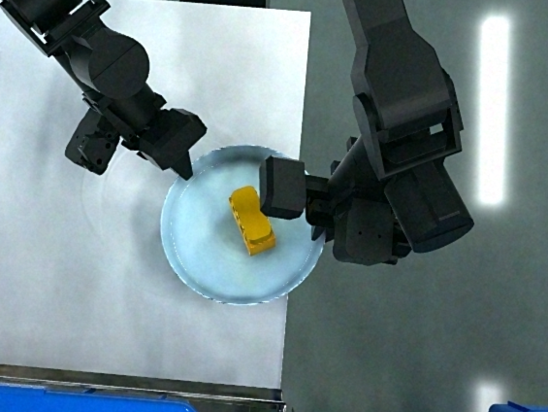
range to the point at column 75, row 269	34.9 in.
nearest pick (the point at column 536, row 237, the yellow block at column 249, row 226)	The yellow block at column 249, row 226.
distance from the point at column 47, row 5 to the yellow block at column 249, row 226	11.6 in.
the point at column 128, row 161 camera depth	36.4 in.
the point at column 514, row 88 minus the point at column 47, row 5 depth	42.6 in.
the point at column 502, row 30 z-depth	71.6 in.
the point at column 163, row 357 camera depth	33.9 in.
